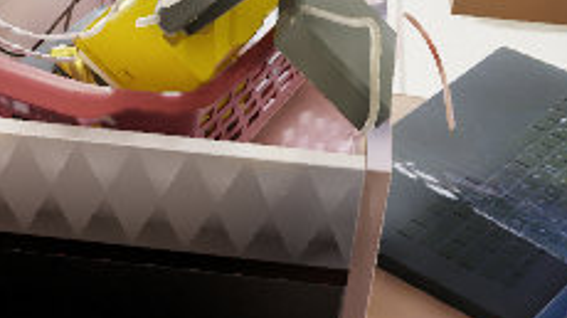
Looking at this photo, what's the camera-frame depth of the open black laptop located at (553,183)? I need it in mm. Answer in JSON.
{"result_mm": 1046}

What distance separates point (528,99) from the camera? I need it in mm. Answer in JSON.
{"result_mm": 1147}

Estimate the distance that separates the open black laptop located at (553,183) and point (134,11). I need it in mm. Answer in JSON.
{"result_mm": 490}

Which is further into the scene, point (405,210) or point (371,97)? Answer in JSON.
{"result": "point (405,210)"}

